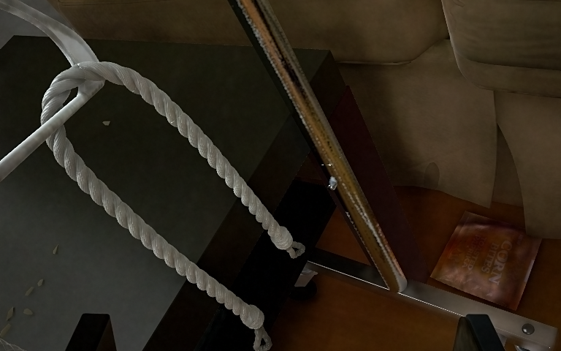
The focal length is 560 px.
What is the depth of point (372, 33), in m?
0.617
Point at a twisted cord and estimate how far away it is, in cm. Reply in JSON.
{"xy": [69, 80], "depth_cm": 33.1}
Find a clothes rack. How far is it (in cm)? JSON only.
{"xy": [304, 102], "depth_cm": 45.1}
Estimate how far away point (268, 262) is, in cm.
68.3
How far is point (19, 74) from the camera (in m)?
0.742
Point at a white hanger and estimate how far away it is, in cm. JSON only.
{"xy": [70, 41], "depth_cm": 35.8}
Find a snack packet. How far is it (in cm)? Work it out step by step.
Pixel: (503, 258)
Opposite edges: (448, 242), (530, 273)
Size in the image = √((530 - 448)² + (273 - 242)²) = 88 px
True size ≈ 12.0 cm
Distance from the camera = focal length · true size / size in the image = 560 · 12.0 / 88 = 76.4 cm
